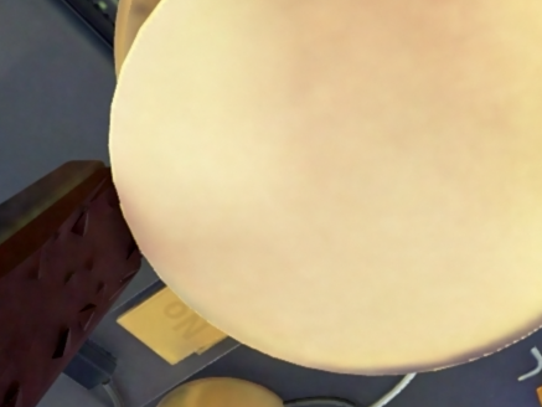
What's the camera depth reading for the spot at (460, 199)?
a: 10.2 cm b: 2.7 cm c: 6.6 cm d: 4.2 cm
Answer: c
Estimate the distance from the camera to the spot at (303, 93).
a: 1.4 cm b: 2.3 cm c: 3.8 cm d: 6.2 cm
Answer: d
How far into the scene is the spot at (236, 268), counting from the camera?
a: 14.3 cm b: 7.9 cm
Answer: b
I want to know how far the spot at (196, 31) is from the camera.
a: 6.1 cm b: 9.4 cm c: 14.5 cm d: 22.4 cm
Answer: a
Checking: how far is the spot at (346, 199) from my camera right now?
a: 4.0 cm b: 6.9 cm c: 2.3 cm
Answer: b
